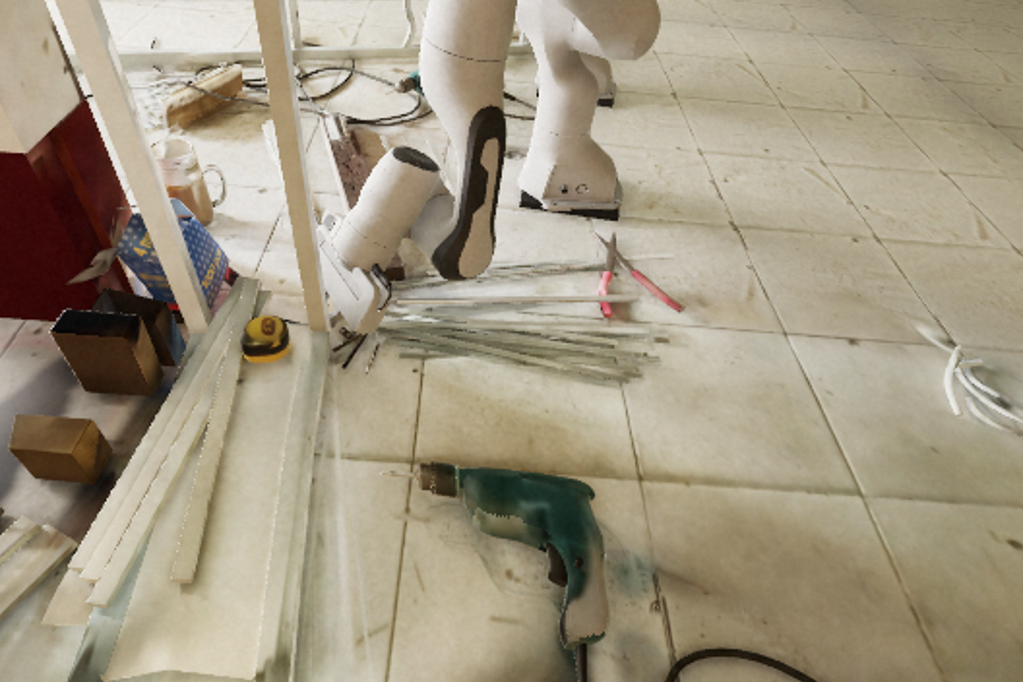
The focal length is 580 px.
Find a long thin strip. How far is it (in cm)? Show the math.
Location: (128, 553)
Endpoints: (97, 607), (216, 391)
Apparent size = sqrt((216 - 97)^2 + (607 - 391)^2) = 247 px
Actual size ≈ 27.8 cm
Depth = focal length * actual size / apparent size = 580 * 27.8 / 247 = 65.3 cm
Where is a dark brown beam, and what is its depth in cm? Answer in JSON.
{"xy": [353, 183], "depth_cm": 116.4}
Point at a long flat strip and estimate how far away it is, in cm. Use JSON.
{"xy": [221, 601], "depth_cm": 61.6}
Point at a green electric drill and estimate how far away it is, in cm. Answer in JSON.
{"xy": [572, 553], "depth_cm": 66.7}
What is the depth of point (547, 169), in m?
1.152
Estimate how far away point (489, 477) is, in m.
0.707
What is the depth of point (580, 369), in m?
0.908
